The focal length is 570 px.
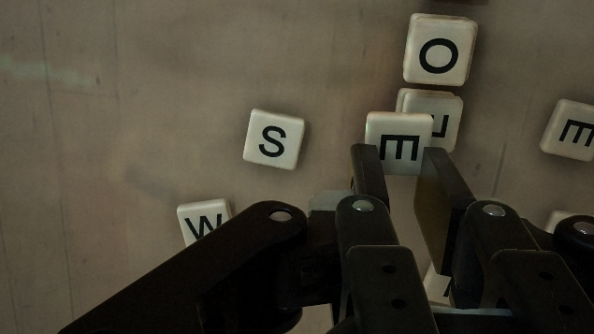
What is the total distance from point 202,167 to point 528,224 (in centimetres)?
11.6

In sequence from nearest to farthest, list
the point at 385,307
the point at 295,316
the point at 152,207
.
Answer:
the point at 385,307 < the point at 295,316 < the point at 152,207

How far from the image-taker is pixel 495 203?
13.0cm

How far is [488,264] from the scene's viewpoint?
109 mm

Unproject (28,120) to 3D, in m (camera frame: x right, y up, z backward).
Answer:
(-0.093, 0.016, -0.200)

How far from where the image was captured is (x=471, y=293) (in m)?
0.132

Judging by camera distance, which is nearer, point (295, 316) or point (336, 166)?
point (295, 316)

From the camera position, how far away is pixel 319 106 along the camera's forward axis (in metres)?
0.196

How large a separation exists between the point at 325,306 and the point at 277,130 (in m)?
0.081

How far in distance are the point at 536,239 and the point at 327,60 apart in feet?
0.301

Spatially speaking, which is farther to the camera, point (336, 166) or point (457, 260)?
point (336, 166)

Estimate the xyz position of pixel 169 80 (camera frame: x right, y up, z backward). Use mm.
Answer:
(-43, 29, -193)

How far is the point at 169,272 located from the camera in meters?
0.100

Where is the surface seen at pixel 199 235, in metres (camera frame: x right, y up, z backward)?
(-0.036, -0.025, -0.213)

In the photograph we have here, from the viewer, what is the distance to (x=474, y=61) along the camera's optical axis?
0.188 metres

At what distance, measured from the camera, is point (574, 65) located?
18.8cm

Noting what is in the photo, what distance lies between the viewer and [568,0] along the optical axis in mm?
179

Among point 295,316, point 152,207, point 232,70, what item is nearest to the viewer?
point 295,316

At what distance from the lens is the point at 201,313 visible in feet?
0.321

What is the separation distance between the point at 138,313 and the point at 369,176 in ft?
0.241

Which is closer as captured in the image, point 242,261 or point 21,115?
point 242,261

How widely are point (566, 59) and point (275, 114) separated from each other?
9.8 centimetres

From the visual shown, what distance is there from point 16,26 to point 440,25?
134 mm
